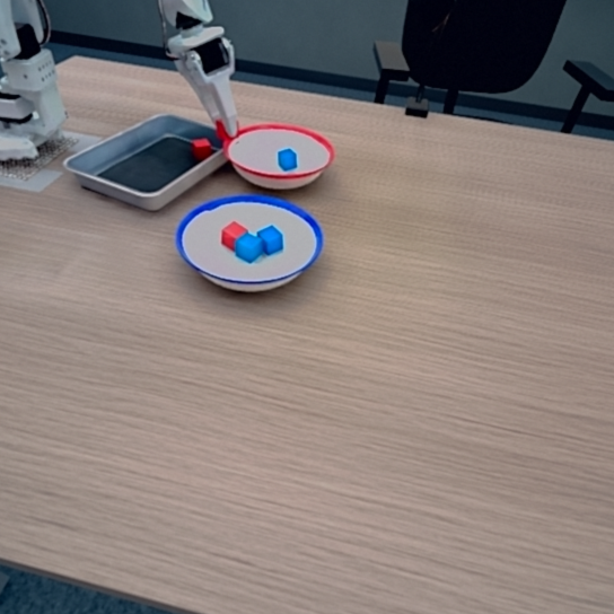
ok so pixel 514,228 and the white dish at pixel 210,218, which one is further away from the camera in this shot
pixel 514,228
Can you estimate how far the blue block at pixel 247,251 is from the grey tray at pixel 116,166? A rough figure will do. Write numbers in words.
twenty-six centimetres
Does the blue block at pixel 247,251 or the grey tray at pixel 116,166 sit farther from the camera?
the grey tray
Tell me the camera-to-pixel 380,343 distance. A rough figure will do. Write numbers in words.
thirty-seven centimetres
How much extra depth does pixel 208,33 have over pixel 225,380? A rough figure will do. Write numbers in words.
ten centimetres
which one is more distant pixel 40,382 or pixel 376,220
pixel 376,220
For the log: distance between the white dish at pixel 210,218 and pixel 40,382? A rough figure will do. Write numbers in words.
twenty-two centimetres
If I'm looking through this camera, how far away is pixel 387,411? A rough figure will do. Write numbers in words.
thirty-two centimetres
